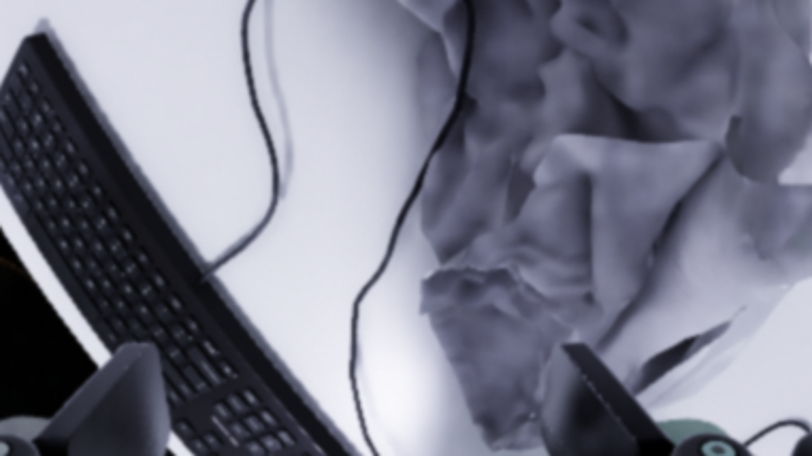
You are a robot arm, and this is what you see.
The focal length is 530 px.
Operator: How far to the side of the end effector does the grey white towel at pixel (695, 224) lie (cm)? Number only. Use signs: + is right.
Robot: 11.3
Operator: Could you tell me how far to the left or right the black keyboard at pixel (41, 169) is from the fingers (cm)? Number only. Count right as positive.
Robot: -24.8
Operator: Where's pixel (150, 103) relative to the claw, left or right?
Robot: left
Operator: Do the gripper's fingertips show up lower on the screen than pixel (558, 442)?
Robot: No.
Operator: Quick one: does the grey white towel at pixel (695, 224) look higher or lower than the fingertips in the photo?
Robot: Higher.
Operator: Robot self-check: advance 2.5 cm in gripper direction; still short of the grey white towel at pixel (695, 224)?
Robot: Yes.
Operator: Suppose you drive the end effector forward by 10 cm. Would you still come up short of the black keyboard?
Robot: Yes.
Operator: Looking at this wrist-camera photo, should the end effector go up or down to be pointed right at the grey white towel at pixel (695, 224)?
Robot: up
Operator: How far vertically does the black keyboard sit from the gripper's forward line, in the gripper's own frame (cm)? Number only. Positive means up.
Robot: 2.6
